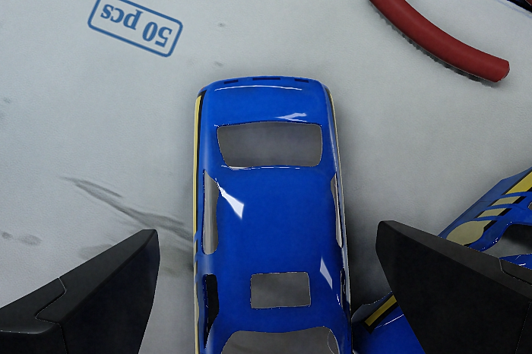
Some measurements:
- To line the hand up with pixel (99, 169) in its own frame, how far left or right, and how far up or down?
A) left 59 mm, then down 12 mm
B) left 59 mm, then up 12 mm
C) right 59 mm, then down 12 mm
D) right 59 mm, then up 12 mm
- B) left 59 mm, then up 12 mm
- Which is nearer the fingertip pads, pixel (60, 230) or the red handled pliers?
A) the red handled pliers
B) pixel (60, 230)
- B) pixel (60, 230)
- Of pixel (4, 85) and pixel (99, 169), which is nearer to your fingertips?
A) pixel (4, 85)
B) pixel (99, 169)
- B) pixel (99, 169)
